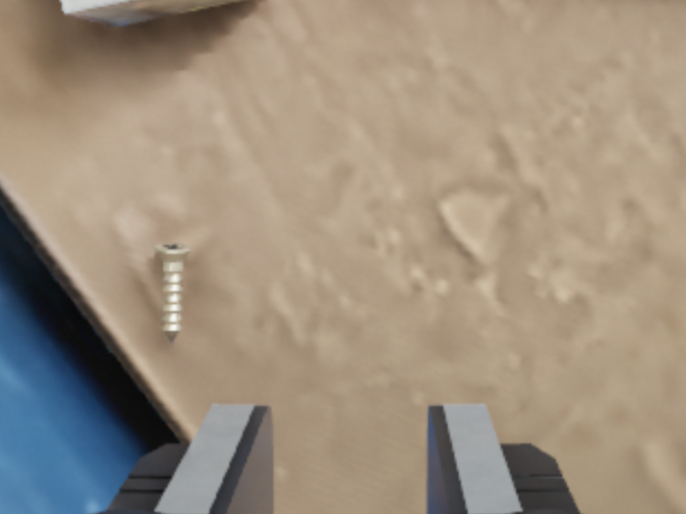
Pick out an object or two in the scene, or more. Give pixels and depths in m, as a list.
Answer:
- metal screw (175,268): 0.232 m

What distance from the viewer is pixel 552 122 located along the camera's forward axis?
0.224 metres

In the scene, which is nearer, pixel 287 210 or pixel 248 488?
pixel 248 488

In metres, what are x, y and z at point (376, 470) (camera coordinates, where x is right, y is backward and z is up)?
(0.006, -0.235, -0.040)

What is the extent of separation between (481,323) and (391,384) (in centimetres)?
2.1

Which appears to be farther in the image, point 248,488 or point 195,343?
point 195,343

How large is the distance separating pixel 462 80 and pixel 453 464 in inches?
4.49

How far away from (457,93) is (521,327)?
0.045 metres

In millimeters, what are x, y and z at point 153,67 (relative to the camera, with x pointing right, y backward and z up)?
(-36, -233, 36)

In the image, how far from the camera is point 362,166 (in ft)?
0.753

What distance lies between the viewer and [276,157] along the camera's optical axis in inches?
9.13

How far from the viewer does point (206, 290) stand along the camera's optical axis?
0.775ft

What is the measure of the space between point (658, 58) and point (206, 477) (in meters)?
0.133

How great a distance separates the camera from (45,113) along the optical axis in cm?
23.7

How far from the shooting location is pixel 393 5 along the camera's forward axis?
8.90 inches

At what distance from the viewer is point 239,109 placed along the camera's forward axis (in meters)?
0.232

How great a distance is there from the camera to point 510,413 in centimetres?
23.0

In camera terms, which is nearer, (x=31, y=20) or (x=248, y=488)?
(x=248, y=488)
